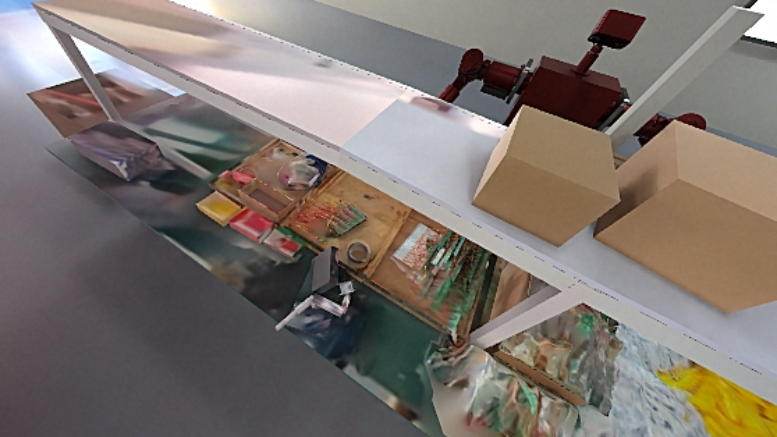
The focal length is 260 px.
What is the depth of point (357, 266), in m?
1.02
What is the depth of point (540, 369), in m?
0.74
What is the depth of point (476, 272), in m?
1.08
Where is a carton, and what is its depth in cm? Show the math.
Location: (539, 185)
Edge pixels: (494, 148), (613, 206)
Apparent size = √((613 - 494)² + (206 - 148)²) = 132 px
Actual size ≈ 25.8 cm
Distance from the camera = focal length · actual size / apparent size = 260 · 25.8 / 132 = 50.8 cm
